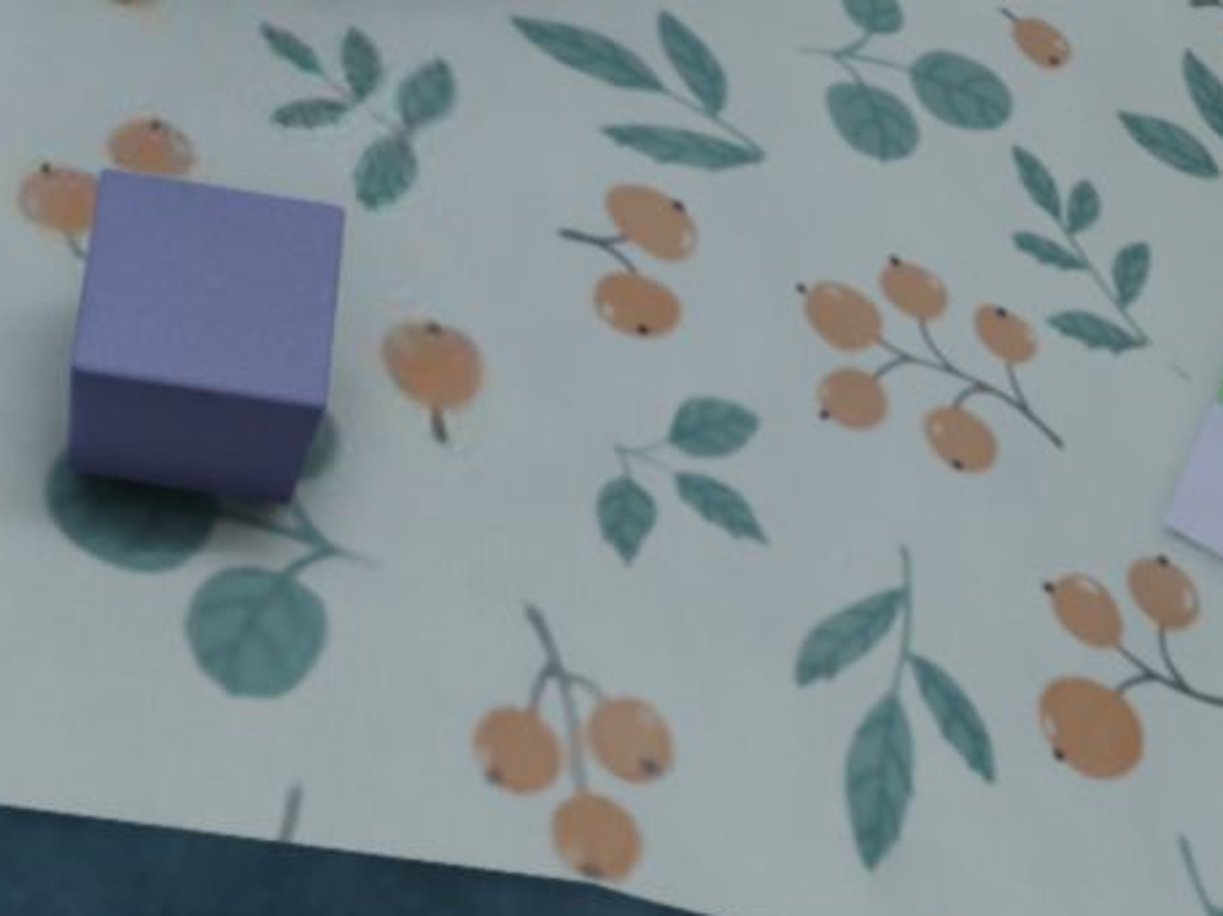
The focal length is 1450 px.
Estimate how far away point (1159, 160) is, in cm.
48.7
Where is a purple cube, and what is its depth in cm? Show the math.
Position in the image: (235, 289)
Endpoints: (182, 487), (228, 185)
Size in the image = sqrt((228 - 182)**2 + (487 - 185)**2) = 305 px
Real size ~ 7.0 cm
Depth = focal length * real size / size in the image = 1450 * 7.0 / 305 = 33.3 cm
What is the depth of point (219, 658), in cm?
32.6
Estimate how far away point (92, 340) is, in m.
0.293
